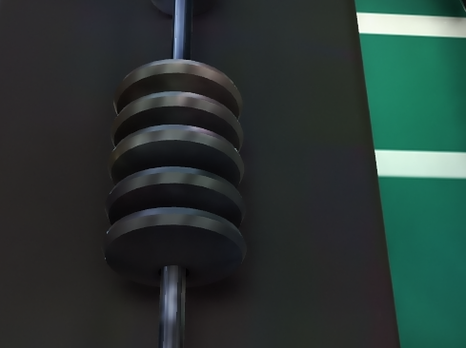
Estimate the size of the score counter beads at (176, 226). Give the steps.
Physical span ≈ 2.8 cm
Edges: (111, 226), (238, 226)
Apparent span = 238 - 111 = 127 px
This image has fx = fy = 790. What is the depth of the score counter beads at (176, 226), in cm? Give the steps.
Depth = focal length × physical span / apparent span = 790 × 2.8 / 127 = 17.4 cm
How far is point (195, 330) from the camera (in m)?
0.195
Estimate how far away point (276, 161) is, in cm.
22.5
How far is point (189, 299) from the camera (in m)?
0.200
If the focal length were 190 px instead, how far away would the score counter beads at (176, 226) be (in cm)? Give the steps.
Depth = focal length × physical span / apparent span = 190 × 2.8 / 127 = 4.2 cm
